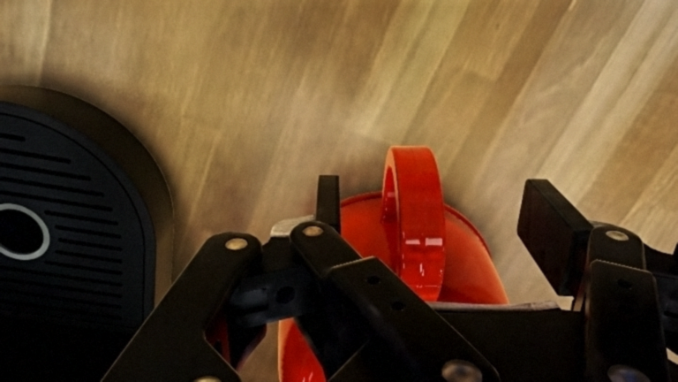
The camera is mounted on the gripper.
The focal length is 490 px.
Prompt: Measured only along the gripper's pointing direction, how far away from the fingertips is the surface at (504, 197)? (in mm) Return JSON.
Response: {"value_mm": 60}

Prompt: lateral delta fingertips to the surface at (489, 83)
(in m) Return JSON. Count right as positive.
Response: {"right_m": 0.035}

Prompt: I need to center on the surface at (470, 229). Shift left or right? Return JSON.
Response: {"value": "right"}

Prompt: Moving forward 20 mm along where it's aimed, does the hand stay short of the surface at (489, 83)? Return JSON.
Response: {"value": true}

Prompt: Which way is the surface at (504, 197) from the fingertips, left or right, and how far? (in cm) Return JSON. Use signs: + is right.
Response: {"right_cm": 5.0}

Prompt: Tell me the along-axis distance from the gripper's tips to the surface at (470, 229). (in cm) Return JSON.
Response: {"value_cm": 4.8}

